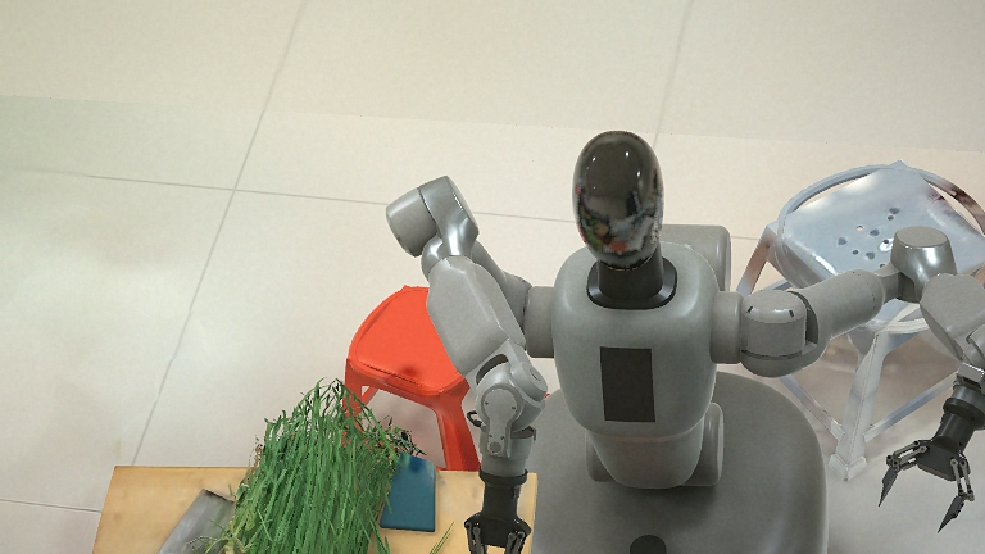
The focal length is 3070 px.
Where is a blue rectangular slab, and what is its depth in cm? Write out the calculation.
Position in the image: (411, 511)
Edge pixels: (391, 490), (435, 493)
Apparent size = √((435 − 391)² + (493 − 490)²) = 44 px
Real size ≈ 6.7 cm
Distance = focal length × real size / apparent size = 3070 × 6.7 / 44 = 467.5 cm
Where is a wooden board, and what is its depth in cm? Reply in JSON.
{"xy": [134, 500], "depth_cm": 457.5}
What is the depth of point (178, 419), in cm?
570.5
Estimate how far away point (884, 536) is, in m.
5.37
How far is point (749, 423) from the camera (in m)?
5.22
